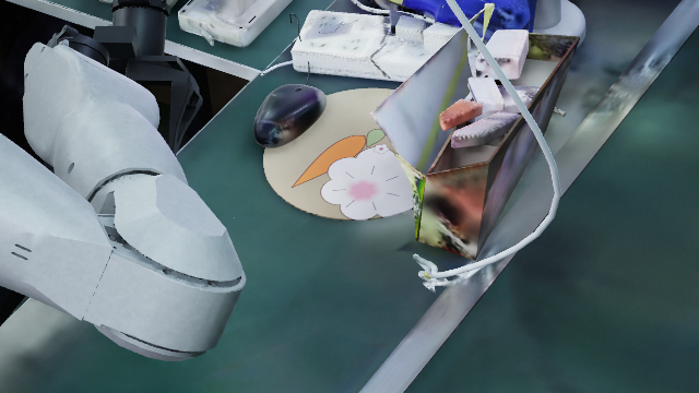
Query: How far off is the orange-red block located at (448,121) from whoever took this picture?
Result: 7.4 feet
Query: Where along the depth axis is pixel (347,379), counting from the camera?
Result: 7.0 feet
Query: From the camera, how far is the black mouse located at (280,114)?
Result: 8.0 feet
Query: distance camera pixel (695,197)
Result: 7.6 feet
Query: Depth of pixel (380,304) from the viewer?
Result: 7.3 feet
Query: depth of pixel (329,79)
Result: 8.3 feet
